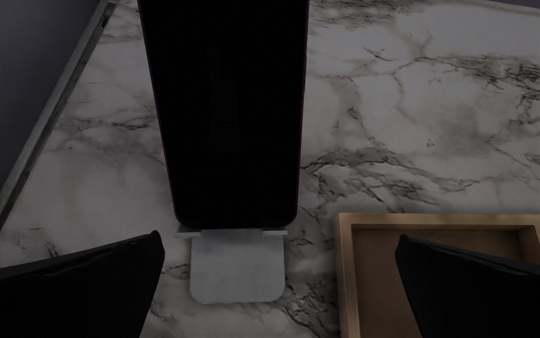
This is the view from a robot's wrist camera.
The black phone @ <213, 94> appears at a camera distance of 16.6 centimetres.
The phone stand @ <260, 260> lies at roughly 25.4 centimetres from the camera.
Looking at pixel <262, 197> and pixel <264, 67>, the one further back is pixel <262, 197>.
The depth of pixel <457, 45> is 34.2 centimetres.
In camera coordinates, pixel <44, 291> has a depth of 6.5 centimetres.
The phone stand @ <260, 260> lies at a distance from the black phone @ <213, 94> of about 13.5 centimetres.
